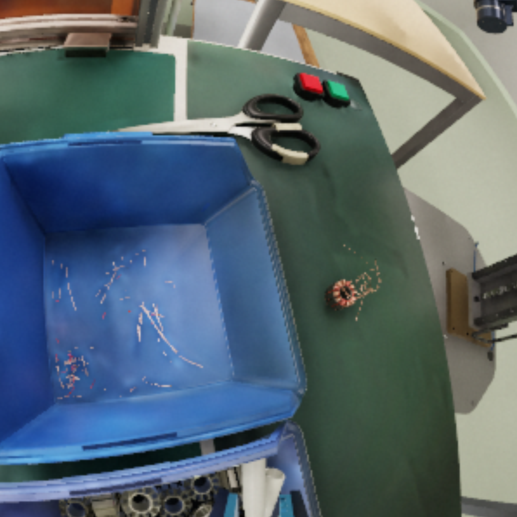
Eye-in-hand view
In tool coordinates, the vertical delta from the gripper's pointing axis to the surface at column 151, row 273 is 9 centimeters up.
In tool coordinates, the vertical delta from the gripper's pointing axis to the blue bin near column 170, row 202 is 13 centimeters up.
In tool coordinates, the vertical delta from the gripper's pointing axis to the surface at column 52, row 35 is 29 centimeters up.
In tool coordinates, the vertical delta from the gripper's pointing axis to the scissors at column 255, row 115 is 22 centimeters up.
Measured from the camera, the scissors are 22 centimeters away.
Projected onto the approach axis, the distance from the fingertips to the white sleeve near column 250, row 474 comes to 3 centimeters.
With the gripper as reference, the blue bin near column 170, row 202 sits to the left.
Only counting the approach direction, the blue bin near column 170, row 202 is forward of the fingertip plane by 5 centimeters.
